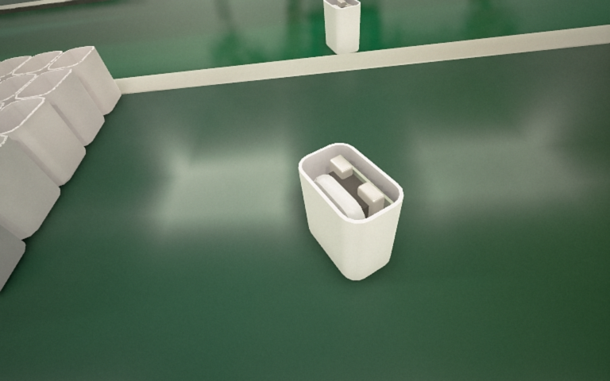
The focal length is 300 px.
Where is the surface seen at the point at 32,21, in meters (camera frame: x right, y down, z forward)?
(-0.521, -0.324, 0.572)

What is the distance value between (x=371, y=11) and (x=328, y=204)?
0.398 m

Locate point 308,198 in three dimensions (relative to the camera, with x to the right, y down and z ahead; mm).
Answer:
(2, 3, 132)

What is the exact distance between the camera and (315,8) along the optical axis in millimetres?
445

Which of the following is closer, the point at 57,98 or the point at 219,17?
the point at 57,98

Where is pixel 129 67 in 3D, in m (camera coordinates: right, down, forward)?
(-0.214, -0.150, 0.364)

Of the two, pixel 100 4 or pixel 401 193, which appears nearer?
pixel 401 193

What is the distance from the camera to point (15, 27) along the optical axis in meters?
0.553

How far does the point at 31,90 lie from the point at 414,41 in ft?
1.150

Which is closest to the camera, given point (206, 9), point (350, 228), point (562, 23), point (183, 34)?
point (350, 228)

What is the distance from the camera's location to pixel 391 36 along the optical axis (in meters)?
0.345

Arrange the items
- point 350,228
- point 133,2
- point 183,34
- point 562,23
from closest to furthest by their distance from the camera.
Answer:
point 350,228 < point 562,23 < point 183,34 < point 133,2

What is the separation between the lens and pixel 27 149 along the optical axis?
184mm

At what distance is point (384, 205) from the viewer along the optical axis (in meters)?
0.119

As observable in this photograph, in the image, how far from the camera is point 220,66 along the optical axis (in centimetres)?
33.8

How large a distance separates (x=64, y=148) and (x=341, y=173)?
0.663 ft

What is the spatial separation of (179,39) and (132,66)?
84 mm

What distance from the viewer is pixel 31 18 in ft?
1.923

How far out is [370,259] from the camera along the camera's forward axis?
12.6cm

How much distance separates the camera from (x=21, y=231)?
0.566ft

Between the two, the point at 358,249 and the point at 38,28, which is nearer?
the point at 358,249

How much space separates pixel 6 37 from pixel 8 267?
58.2 cm

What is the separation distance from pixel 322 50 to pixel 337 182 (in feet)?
0.863
